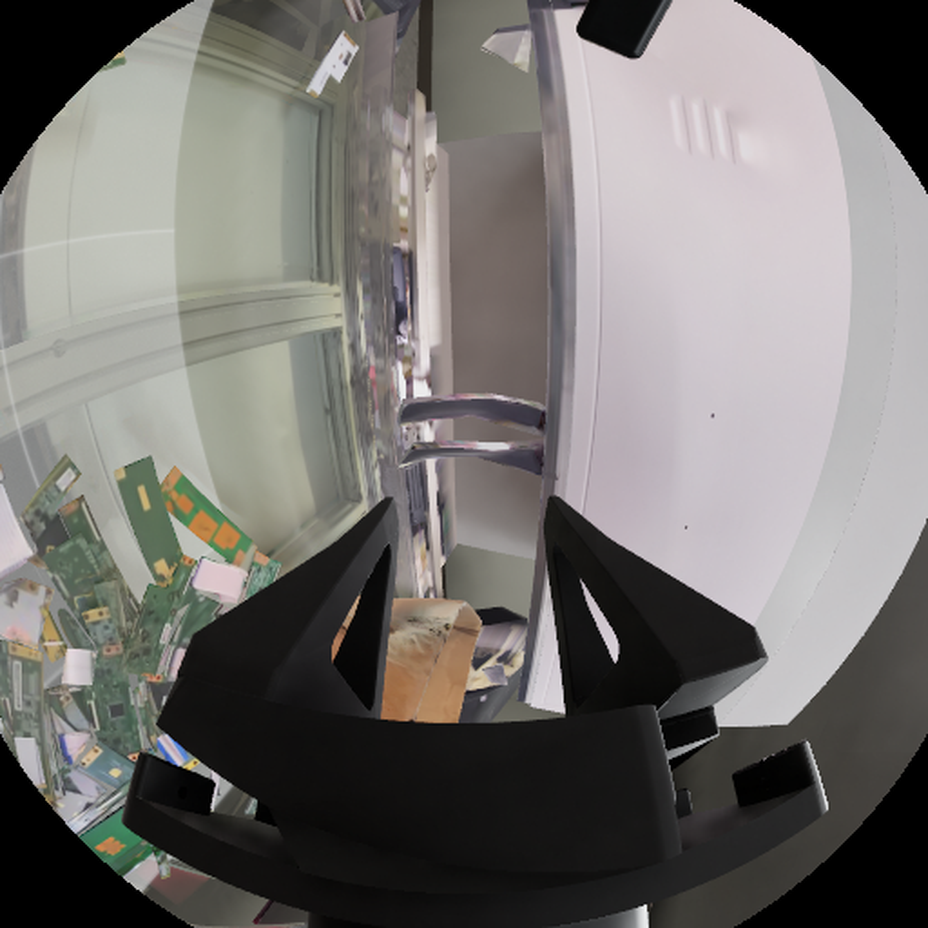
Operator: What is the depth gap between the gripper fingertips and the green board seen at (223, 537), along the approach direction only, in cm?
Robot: The green board seen at (223, 537) lies ahead of the gripper tips, along the gripper axis, by 11.2 cm.
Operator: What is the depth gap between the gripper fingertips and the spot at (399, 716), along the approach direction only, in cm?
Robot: The spot at (399, 716) lies ahead of the gripper tips, along the gripper axis, by 0.5 cm.
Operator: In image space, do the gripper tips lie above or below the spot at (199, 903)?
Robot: In the frame, the gripper tips are above the spot at (199, 903).
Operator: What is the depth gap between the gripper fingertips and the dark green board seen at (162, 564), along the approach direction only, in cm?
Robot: The dark green board seen at (162, 564) lies ahead of the gripper tips, along the gripper axis, by 5.0 cm.
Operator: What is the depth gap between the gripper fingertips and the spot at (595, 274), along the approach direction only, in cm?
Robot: The spot at (595, 274) lies ahead of the gripper tips, along the gripper axis, by 29.8 cm.
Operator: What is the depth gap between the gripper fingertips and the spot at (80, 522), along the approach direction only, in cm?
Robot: The spot at (80, 522) lies ahead of the gripper tips, along the gripper axis, by 1.7 cm.
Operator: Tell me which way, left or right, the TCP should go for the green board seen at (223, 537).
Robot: In the photo, the green board seen at (223, 537) is found to the left of the gripper.
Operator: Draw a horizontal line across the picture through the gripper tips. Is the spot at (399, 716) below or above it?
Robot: In the picture, the spot at (399, 716) is below the gripper tips.
